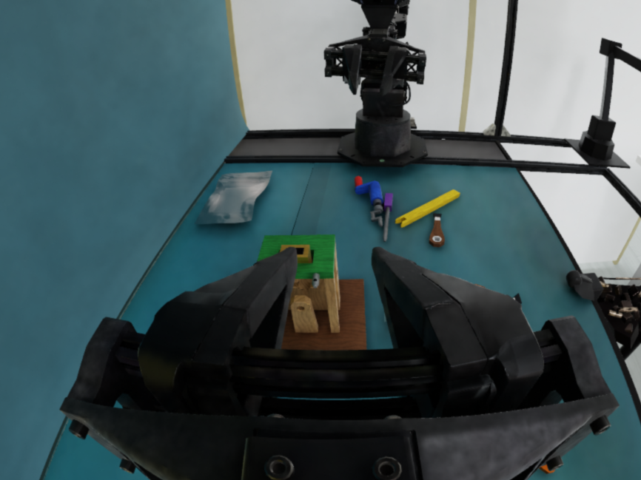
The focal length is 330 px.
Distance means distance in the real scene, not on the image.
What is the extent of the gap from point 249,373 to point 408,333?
6.7 centimetres

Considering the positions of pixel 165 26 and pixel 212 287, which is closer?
pixel 212 287

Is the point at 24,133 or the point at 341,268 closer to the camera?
the point at 24,133

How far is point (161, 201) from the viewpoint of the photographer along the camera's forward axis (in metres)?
0.57

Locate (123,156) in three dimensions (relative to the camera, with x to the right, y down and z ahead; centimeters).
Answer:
(-32.1, -12.2, 46.0)

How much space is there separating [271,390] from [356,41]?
0.49 meters

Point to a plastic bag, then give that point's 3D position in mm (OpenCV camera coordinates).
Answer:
[237, 208], at (-152, -55, 600)

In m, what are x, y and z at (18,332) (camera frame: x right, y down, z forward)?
(-0.358, 0.123, 0.273)

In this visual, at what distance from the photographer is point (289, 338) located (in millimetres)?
395

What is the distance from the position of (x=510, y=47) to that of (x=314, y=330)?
30.74 inches

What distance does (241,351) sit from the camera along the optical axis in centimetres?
8.7

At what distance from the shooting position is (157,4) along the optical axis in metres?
0.45

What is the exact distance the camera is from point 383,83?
38.6 cm

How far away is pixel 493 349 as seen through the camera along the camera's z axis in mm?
69

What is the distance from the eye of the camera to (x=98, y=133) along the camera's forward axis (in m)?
0.40

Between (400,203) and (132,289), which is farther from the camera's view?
(400,203)

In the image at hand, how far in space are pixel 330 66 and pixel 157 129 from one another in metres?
0.33

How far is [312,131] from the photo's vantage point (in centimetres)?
87.1
